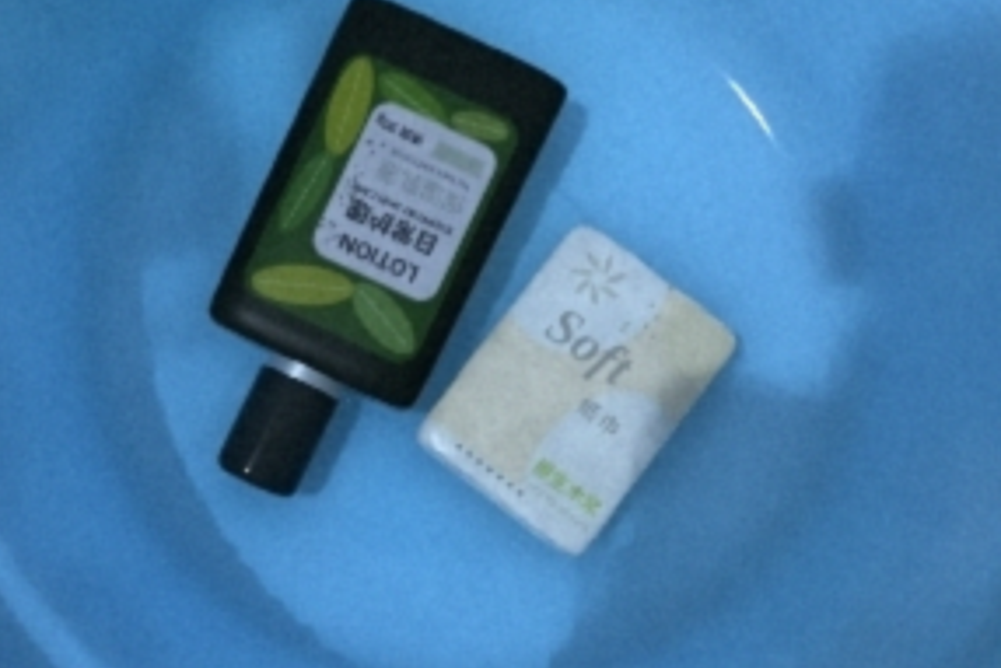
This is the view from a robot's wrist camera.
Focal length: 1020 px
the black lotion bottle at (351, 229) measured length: 89 mm
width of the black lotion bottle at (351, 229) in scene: 55 mm
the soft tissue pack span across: 66 mm
